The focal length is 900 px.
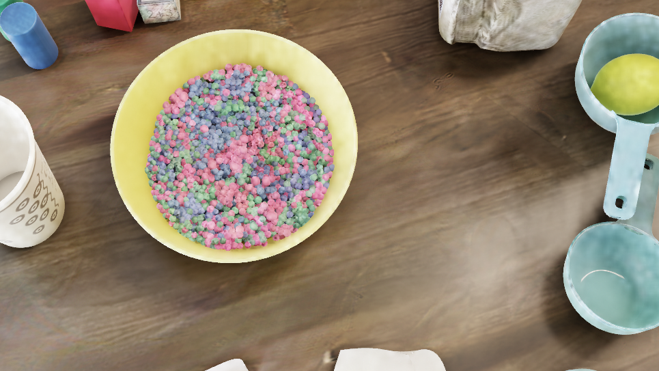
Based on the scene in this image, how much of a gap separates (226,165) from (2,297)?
0.632 feet

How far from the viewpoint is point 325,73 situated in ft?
2.13

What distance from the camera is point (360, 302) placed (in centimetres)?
66.3

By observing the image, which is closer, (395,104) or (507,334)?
(507,334)

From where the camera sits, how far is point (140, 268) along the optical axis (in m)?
0.67

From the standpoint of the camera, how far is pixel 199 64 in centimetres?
67.2

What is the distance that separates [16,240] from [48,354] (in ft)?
0.28

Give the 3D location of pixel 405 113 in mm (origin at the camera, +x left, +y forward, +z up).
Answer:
(-61, 709, 57)

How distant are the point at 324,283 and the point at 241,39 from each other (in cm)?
19.1

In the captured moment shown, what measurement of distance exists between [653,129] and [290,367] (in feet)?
1.03

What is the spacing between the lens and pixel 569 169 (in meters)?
0.70

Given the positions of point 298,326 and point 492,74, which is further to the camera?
point 492,74

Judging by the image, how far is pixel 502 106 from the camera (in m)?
0.71

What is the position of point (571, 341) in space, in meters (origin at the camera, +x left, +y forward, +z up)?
(-0.176, 0.655, -0.113)

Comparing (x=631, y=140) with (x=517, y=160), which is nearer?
(x=631, y=140)

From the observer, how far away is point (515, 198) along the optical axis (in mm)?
688

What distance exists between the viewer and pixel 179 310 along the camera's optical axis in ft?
2.17
